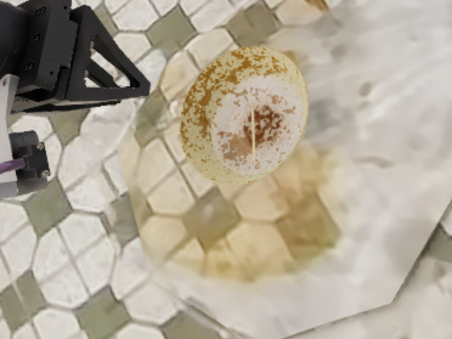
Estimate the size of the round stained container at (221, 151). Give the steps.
True span ≈ 11.3 cm
Opposite edges: (244, 47), (244, 184)
Apparent span = 184 - 47 = 137 px
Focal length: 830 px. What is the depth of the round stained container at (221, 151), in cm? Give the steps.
Depth = focal length × true span / apparent span = 830 × 11.3 / 137 = 68.5 cm
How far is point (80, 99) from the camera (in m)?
0.552
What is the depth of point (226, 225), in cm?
67.3
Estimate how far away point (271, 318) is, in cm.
63.8
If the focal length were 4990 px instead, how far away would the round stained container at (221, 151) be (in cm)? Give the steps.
Depth = focal length × true span / apparent span = 4990 × 11.3 / 137 = 411.6 cm
